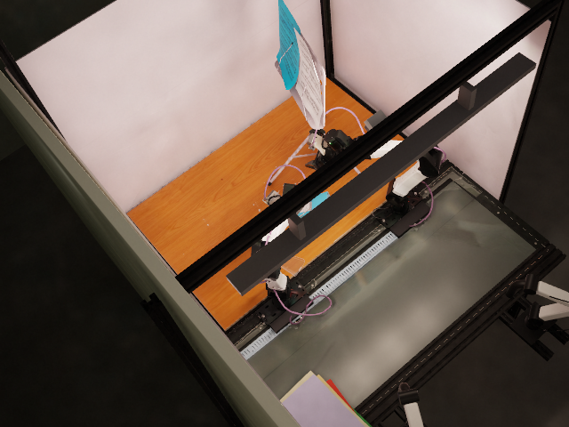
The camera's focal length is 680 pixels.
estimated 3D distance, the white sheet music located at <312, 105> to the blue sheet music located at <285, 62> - 0.25 metres
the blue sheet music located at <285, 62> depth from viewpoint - 2.51 metres
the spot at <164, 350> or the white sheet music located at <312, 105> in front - the white sheet music located at <312, 105>
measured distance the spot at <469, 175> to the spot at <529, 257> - 0.42 metres
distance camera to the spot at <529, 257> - 2.56 metres
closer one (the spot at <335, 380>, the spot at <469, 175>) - the spot at <335, 380>
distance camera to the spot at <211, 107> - 2.82 metres
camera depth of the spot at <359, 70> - 2.98 metres
